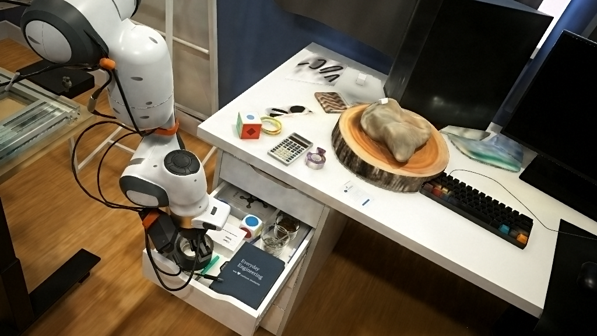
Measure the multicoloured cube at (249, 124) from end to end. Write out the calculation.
Physical size ≈ 7.7 cm
Edges: (249, 111), (249, 139)
Size in pixels = 139 - 111 = 28 px
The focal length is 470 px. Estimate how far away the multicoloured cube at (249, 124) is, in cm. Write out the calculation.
Depth = focal length * physical size / size in pixels = 470 * 7.7 / 28 = 129.2 cm
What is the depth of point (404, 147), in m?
1.253
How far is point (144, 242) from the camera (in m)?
1.889
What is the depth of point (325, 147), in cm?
136.4
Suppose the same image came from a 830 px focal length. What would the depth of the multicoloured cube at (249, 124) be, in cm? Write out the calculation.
Depth = focal length * physical size / size in pixels = 830 * 7.7 / 28 = 228.2 cm
